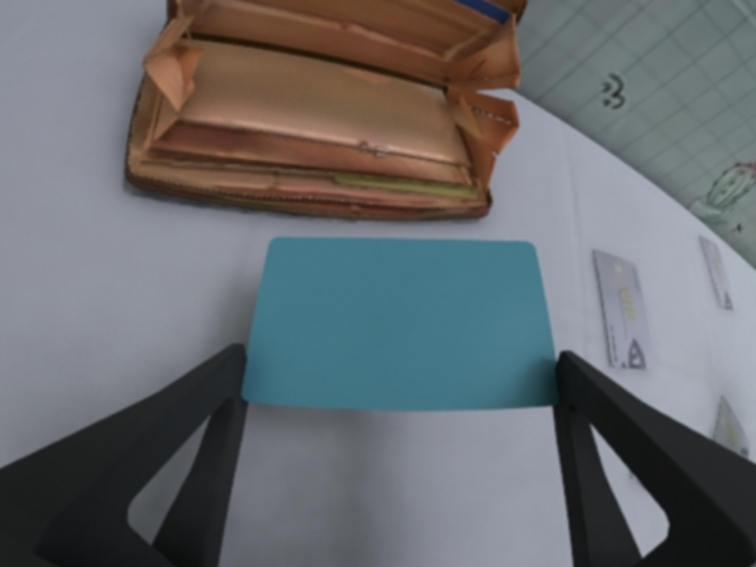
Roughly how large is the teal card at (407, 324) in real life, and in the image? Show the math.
True size ~ 8.6 cm
Endpoints: (253, 322), (550, 326)
Size in the image = sqrt((550 - 253)**2 + (326 - 322)**2) = 297 px
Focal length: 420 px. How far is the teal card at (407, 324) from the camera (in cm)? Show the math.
Distance = focal length * true size / size in the image = 420 * 8.6 / 297 = 12.2 cm
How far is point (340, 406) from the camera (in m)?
0.103
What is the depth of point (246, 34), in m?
0.199
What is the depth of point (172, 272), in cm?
15.9
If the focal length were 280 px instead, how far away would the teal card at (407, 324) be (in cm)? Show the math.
Distance = focal length * true size / size in the image = 280 * 8.6 / 297 = 8.1 cm
